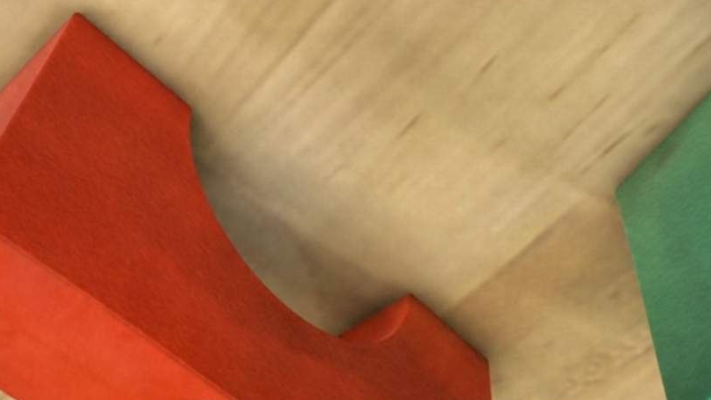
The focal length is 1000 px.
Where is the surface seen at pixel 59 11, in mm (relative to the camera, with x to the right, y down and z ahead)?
(-68, -43, 230)

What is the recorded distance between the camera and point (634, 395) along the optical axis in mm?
298

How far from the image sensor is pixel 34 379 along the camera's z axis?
0.641ft

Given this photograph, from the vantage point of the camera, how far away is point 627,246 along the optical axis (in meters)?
0.26

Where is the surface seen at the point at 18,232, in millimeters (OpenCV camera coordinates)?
(-60, 6, 177)

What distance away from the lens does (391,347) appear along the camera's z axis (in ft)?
0.82

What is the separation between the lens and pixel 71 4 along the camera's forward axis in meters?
0.23

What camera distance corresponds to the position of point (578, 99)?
0.778ft

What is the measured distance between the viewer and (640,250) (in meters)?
0.23

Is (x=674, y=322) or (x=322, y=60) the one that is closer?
(x=674, y=322)

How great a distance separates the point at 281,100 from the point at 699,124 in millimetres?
96

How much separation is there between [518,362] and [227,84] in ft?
0.39

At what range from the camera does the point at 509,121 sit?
0.793 ft

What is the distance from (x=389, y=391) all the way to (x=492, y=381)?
67 millimetres

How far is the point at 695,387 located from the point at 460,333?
0.327 feet

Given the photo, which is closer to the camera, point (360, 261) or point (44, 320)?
point (44, 320)

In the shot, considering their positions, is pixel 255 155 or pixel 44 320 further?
pixel 255 155

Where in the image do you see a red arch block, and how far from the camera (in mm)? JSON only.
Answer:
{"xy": [68, 285], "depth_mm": 179}
